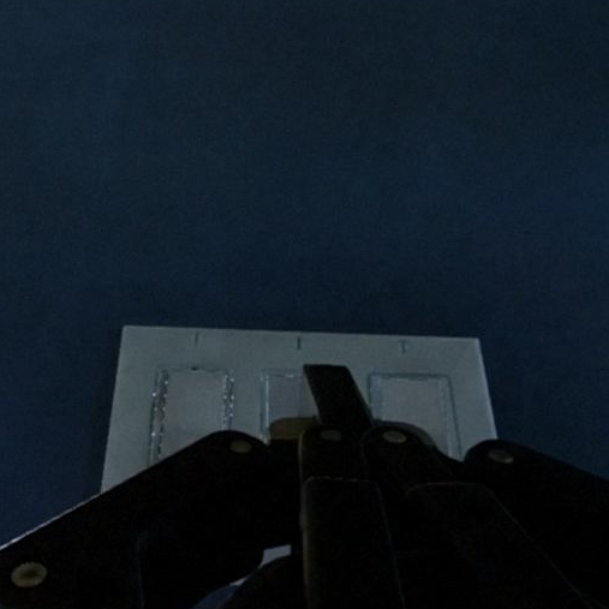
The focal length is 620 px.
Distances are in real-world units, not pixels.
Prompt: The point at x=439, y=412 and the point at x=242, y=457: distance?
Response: approx. 172 mm

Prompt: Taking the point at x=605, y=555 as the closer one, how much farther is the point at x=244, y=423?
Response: approx. 148 mm

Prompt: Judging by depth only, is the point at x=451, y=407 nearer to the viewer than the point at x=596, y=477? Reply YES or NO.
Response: NO

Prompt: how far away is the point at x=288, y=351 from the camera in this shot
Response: approx. 281 mm

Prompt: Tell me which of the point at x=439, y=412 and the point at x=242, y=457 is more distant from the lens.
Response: the point at x=439, y=412

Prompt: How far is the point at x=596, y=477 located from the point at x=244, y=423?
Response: approx. 159 mm

